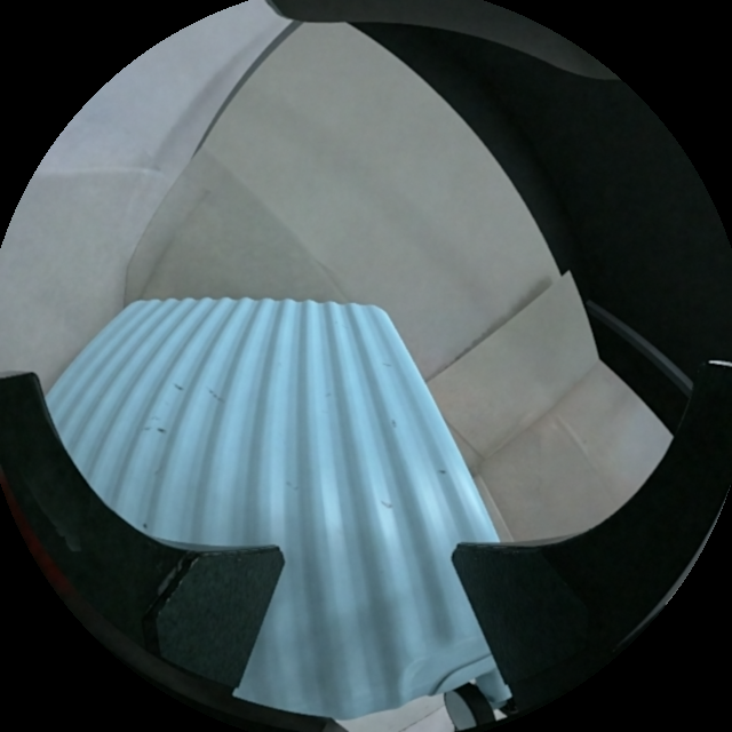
Estimate how far pixel (86, 383) lies from pixel (305, 325) in the physical scene. approx. 23.5 centimeters
i need the depth for pixel (305, 325) approx. 27.1 centimeters
I'd like to know which is nearer the camera: pixel (257, 334) or pixel (450, 204). pixel (257, 334)
Depth reading at pixel (239, 297)? approx. 40.9 centimeters
